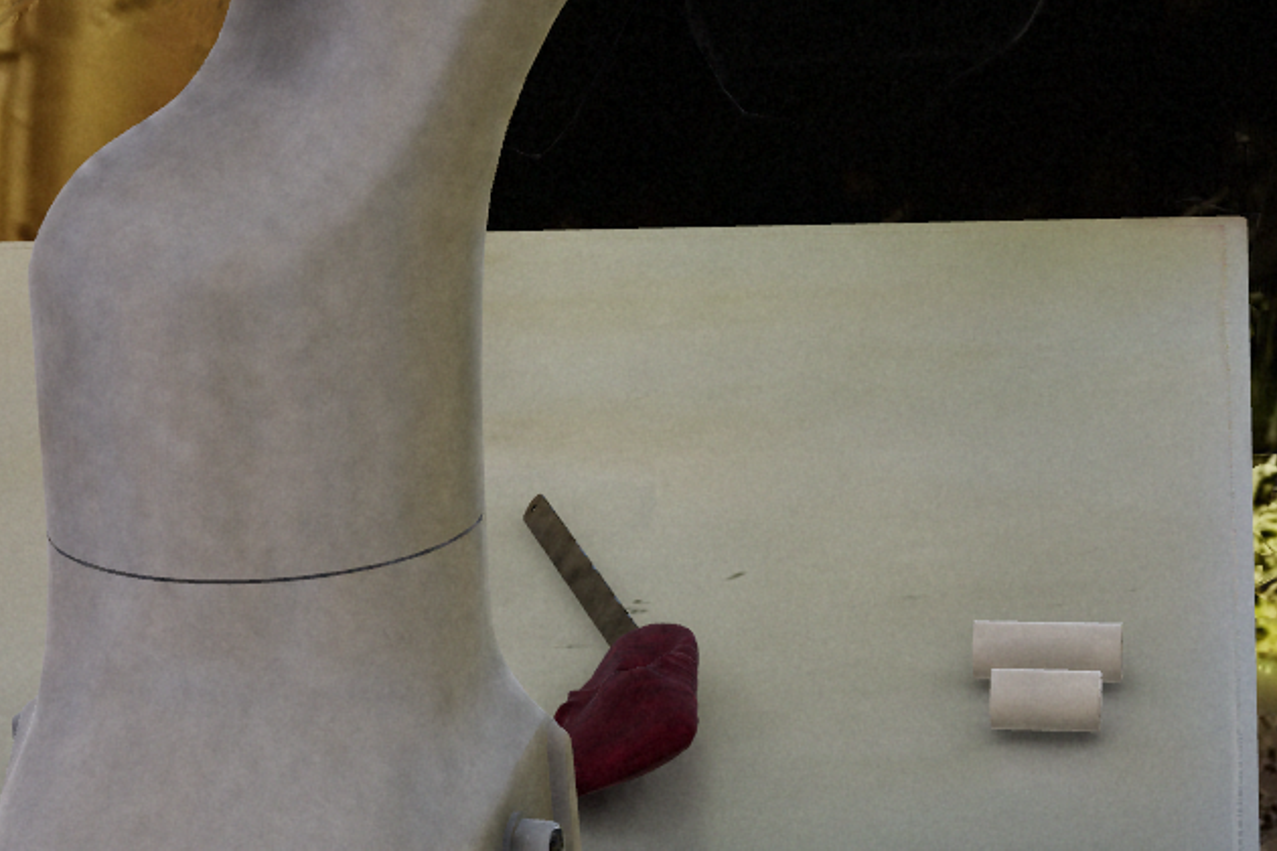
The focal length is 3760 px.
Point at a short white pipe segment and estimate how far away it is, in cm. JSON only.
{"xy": [1036, 695], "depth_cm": 118.2}
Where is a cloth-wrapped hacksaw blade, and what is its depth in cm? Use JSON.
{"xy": [635, 722], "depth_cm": 113.0}
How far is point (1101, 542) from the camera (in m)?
1.379
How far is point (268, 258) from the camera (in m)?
0.873
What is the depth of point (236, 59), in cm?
92.5
